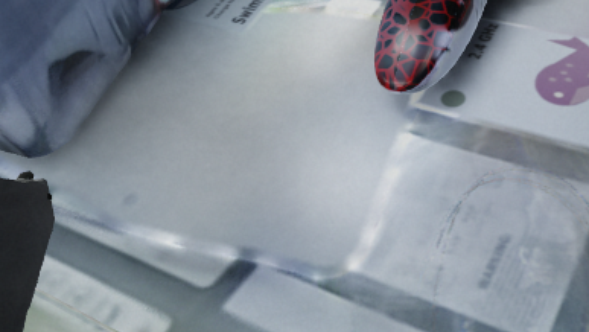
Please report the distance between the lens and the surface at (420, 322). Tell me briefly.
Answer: Estimated at 31.5 cm.
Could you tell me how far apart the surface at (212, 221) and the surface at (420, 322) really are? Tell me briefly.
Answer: ~12.7 cm
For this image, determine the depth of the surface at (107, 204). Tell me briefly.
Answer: It's 40.5 cm away.
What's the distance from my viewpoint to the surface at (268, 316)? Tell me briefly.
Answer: It's roughly 33.5 cm from the lens.
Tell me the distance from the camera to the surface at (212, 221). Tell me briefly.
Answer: It's 37.9 cm away.
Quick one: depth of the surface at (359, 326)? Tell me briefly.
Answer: Approximately 32.1 cm.
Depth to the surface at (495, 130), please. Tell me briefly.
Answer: About 37.5 cm.
